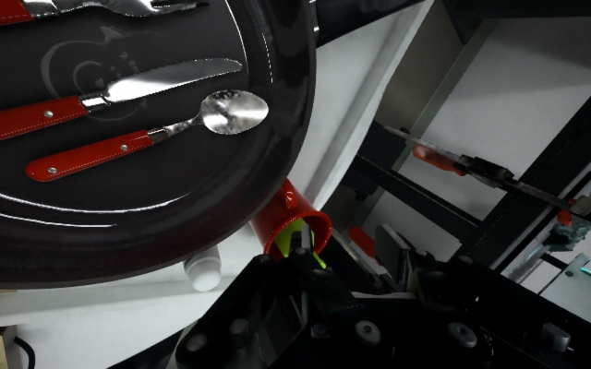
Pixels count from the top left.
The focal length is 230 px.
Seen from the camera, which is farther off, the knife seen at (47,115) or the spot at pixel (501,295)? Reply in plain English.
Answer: Of the two, the knife seen at (47,115) and the spot at pixel (501,295), the farther is the knife seen at (47,115).
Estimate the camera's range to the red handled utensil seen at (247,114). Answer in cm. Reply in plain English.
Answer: From the lens, the red handled utensil seen at (247,114) is about 22.4 cm away.
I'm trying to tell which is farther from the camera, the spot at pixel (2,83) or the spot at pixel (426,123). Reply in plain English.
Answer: Comparing the spot at pixel (2,83) with the spot at pixel (426,123), the object at greater depth is the spot at pixel (426,123).
